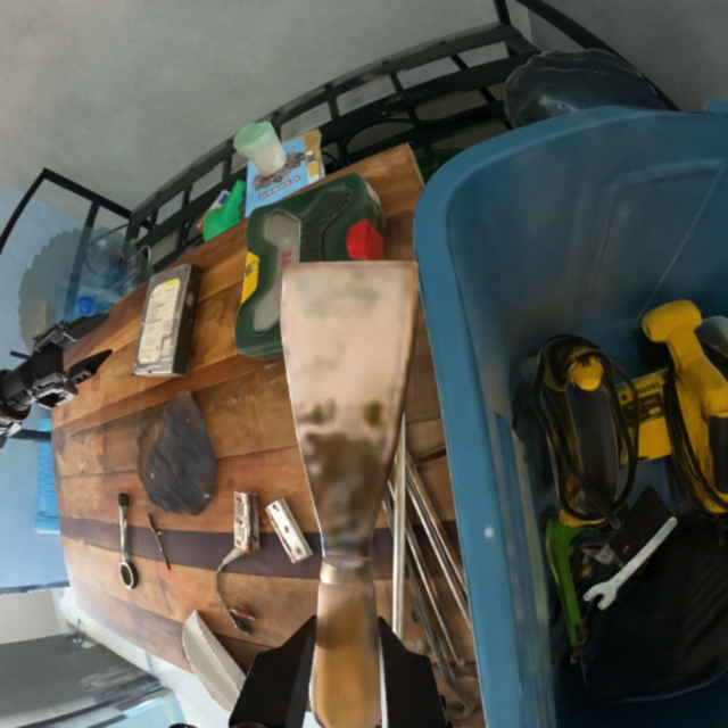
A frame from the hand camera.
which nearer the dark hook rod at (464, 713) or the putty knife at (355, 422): putty knife
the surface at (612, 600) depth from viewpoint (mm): 379
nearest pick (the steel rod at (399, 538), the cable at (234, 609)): steel rod
